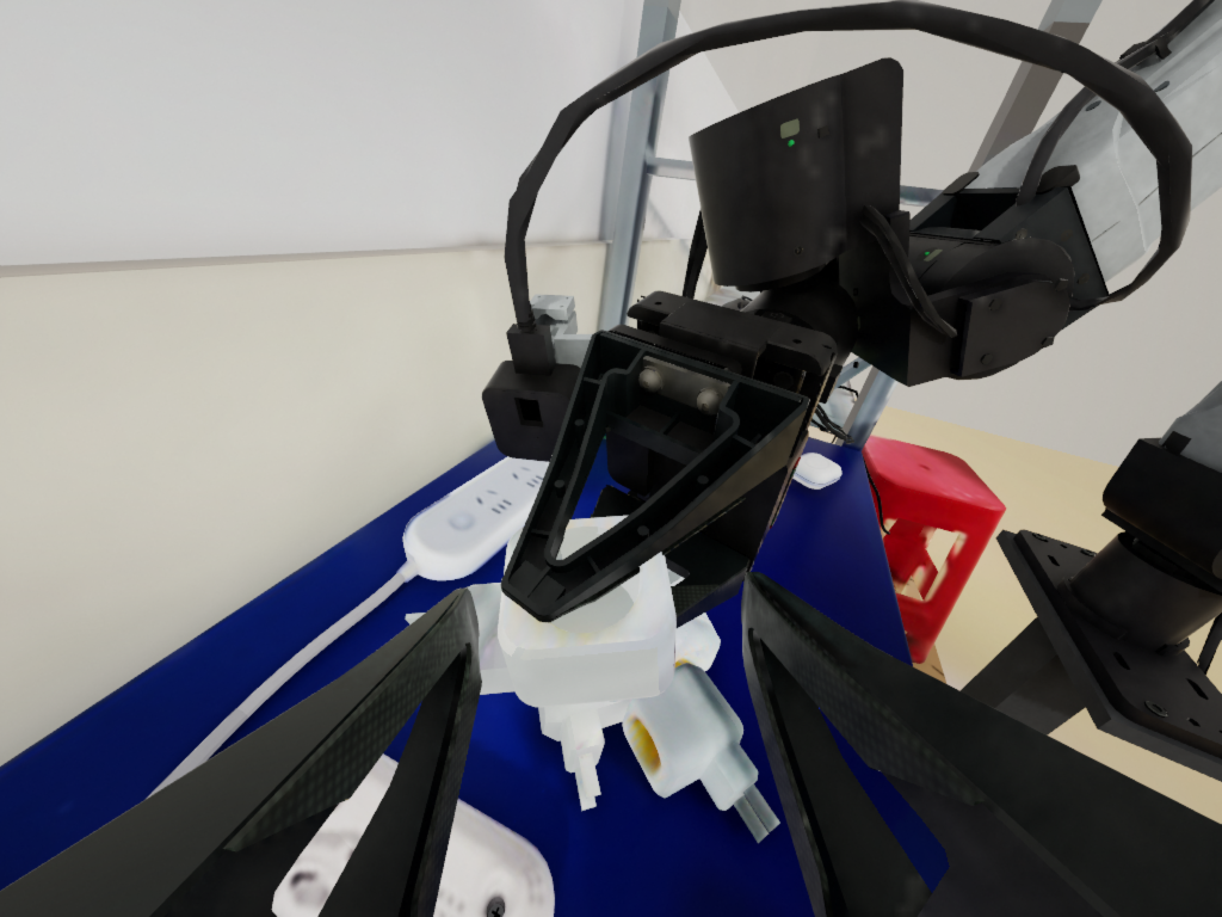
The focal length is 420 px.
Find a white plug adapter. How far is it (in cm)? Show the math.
Pixel: (707, 736)
Opposite edges: (653, 789), (739, 742)
Apparent span = sqrt((739 - 653)**2 + (789 - 742)**2) = 98 px
Actual span ~ 4.7 cm
Depth = focal length * actual span / apparent span = 420 * 4.7 / 98 = 20.1 cm
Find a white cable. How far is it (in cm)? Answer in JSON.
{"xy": [321, 641], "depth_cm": 23.3}
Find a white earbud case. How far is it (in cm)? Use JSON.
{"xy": [820, 468], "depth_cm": 46.5}
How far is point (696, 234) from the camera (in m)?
0.222
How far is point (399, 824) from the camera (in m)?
0.072
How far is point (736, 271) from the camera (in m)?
0.177
